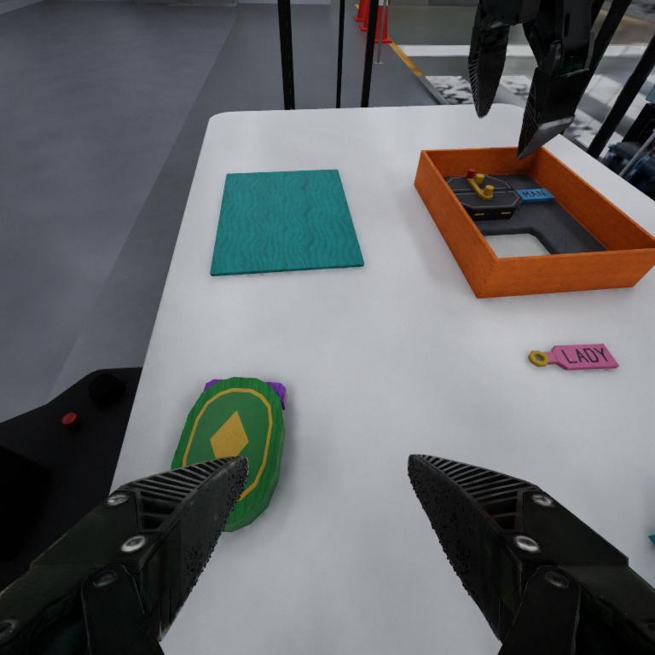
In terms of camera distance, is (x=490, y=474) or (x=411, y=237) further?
(x=411, y=237)

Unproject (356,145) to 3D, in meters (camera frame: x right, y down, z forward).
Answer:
(0.045, -0.289, 0.530)

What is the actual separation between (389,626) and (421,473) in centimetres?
9.7

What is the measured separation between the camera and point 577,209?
1.241 ft

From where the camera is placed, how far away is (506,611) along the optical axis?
0.078 m

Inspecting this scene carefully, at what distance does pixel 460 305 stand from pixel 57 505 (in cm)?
76.7

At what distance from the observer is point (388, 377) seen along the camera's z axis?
25.9cm

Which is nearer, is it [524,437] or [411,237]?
[524,437]

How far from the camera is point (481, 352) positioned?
0.275m

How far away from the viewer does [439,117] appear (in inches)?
24.11

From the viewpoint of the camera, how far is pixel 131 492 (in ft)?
0.332

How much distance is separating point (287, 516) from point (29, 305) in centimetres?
166.0

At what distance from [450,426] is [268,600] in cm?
15.0

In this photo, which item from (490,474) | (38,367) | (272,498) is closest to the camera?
(490,474)

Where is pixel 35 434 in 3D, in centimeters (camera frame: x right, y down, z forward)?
(-60.6, 22.2, 69.2)

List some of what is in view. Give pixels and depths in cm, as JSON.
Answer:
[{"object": "lady tag", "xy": [574, 357], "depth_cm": 26.7}, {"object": "cover", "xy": [323, 231], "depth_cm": 37.4}]

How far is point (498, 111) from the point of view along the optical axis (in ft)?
2.087

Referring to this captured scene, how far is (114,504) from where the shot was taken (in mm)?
95
